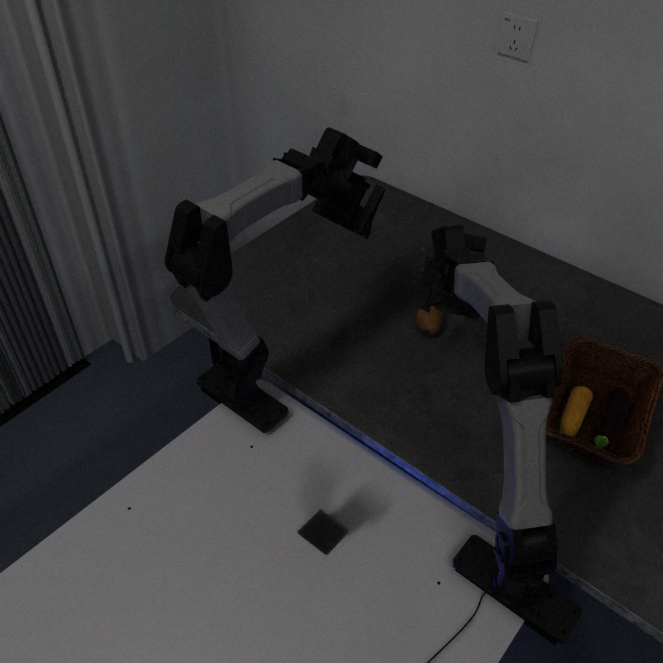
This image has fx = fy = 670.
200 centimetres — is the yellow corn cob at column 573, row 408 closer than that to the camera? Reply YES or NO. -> YES.
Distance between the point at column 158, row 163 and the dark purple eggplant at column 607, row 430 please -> Approximately 151 centimetres.
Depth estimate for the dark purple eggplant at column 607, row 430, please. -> Approximately 126 centimetres.
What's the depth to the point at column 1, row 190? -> Approximately 188 centimetres.
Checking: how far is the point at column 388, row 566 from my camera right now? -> Approximately 110 centimetres.
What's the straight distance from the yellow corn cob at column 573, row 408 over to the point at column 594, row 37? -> Approximately 76 centimetres.
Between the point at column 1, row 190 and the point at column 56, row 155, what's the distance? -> Approximately 20 centimetres.
